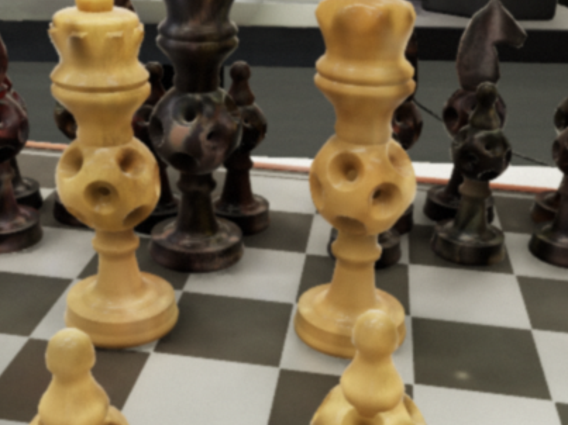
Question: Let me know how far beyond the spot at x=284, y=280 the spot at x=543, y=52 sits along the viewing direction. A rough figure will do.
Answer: Roughly 12 inches.

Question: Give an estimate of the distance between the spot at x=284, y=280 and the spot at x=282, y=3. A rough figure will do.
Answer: Roughly 11 inches.

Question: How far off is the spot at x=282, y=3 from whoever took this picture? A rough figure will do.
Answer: Roughly 20 inches.

